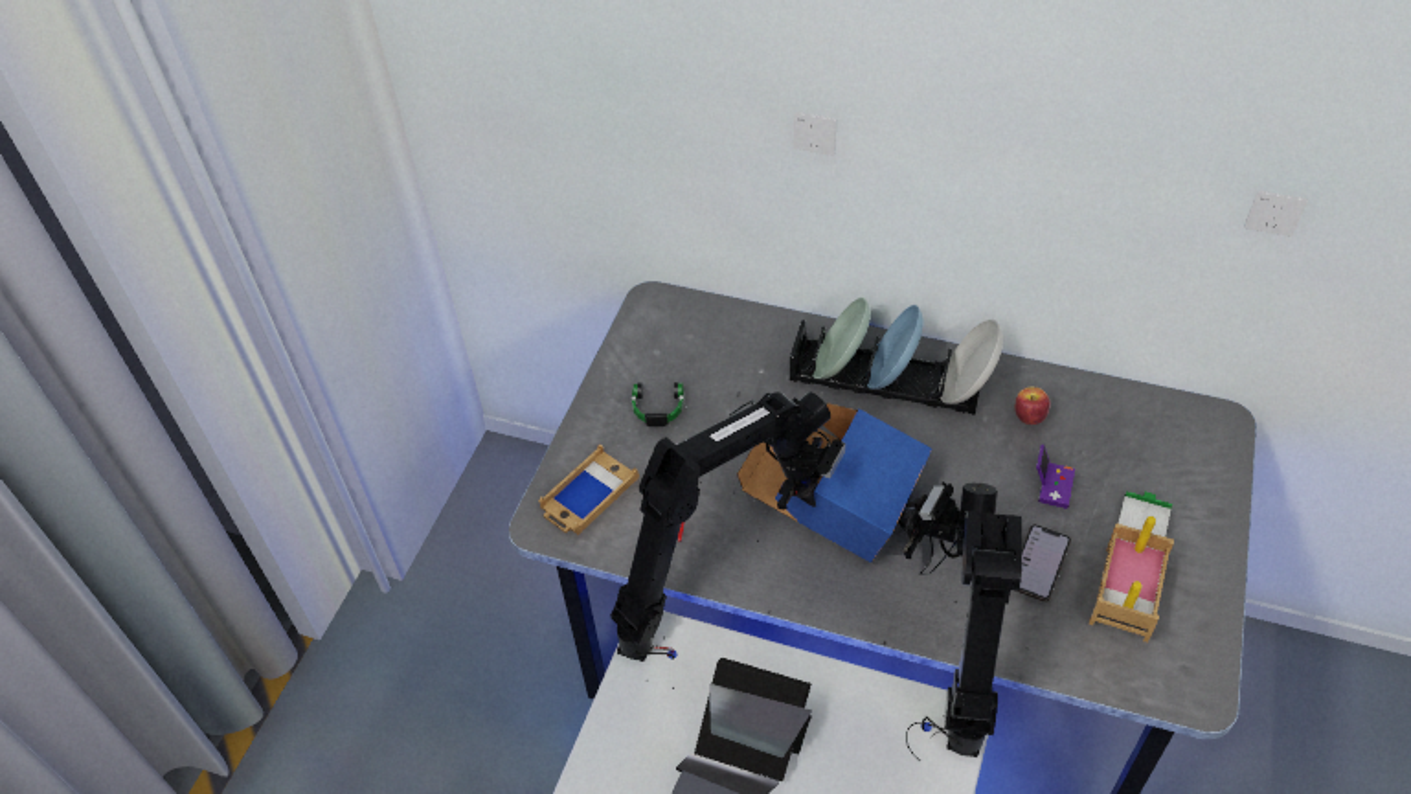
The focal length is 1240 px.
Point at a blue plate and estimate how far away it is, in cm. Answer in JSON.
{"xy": [901, 348], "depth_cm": 260.4}
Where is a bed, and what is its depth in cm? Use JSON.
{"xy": [1138, 524], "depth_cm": 237.2}
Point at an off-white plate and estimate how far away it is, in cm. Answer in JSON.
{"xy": [961, 381], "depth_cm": 259.3}
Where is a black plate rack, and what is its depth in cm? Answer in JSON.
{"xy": [919, 388], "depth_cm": 262.3}
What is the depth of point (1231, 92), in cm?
207.4
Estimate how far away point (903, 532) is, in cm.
240.5
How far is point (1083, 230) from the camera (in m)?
2.384
